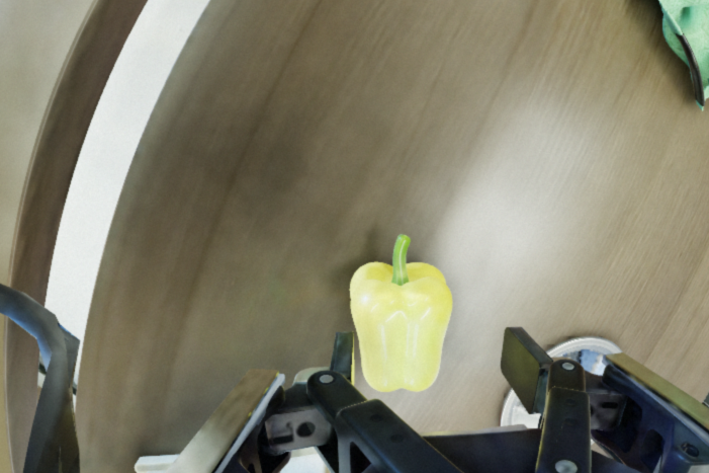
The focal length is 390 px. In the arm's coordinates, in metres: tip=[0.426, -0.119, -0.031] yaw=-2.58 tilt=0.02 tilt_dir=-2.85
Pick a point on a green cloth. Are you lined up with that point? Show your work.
Green cloth: pixel (690, 15)
Spot straight below the gripper: (416, 316)
Gap right in the picture ≈ 0.173 m
Gap up in the picture ≈ 0.184 m
Picture right, in the arm's axes = (cos(yaw), sin(yaw)) = (cos(-2.58), sin(-2.58)) = (-0.846, -0.533)
Picture up, in the arm's axes = (-sin(yaw), cos(yaw)) = (0.533, -0.846)
Move = gap right × picture right + gap up × picture up = 0.173 × (-0.846, -0.533) + 0.184 × (0.533, -0.846) = (-0.048, -0.248) m
Goal = tip + move = (0.426, -0.119) + (-0.048, -0.248) = (0.378, -0.367) m
Distance to move = √((-0.048)² + (-0.248)²) = 0.253 m
Lined up (within 0.02 m)? 0.253 ≥ 0.02, so no
